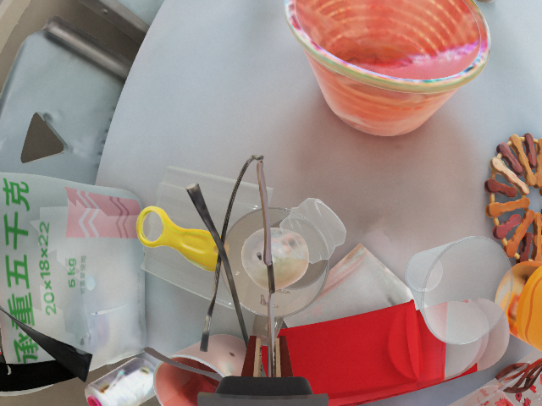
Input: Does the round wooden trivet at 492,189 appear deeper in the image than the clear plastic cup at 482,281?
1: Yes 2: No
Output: 1
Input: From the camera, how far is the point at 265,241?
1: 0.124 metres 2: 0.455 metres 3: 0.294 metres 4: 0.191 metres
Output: 1
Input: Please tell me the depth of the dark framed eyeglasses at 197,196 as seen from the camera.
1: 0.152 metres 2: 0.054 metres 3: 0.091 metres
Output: 1
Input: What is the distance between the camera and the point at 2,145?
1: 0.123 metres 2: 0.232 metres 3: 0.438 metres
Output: 2
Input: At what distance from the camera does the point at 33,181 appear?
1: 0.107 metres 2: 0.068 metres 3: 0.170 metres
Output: 3
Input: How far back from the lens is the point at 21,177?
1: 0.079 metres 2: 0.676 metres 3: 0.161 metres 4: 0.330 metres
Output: 3
